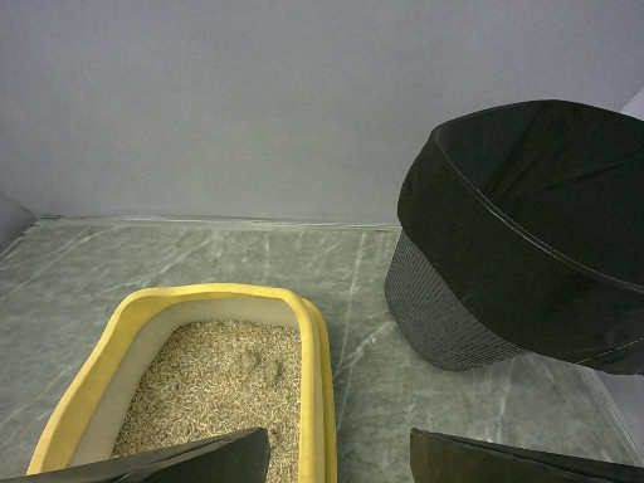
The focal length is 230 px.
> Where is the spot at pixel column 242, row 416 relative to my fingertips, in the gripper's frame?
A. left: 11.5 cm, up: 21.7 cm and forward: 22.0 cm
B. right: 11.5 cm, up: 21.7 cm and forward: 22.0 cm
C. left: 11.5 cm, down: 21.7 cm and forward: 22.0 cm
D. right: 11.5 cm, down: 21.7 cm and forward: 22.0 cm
C. left: 11.5 cm, down: 21.7 cm and forward: 22.0 cm
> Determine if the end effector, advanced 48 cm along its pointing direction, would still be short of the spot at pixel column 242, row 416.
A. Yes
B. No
B. No
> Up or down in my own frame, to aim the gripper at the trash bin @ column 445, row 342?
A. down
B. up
A. down
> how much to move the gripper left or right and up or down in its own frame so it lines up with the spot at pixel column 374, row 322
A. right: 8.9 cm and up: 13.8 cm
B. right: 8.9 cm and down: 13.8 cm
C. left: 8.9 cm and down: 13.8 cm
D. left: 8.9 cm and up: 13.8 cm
B. right: 8.9 cm and down: 13.8 cm
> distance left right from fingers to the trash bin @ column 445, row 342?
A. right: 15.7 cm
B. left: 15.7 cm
A. right: 15.7 cm
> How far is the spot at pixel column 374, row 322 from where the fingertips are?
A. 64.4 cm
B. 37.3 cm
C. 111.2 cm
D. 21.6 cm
B. 37.3 cm
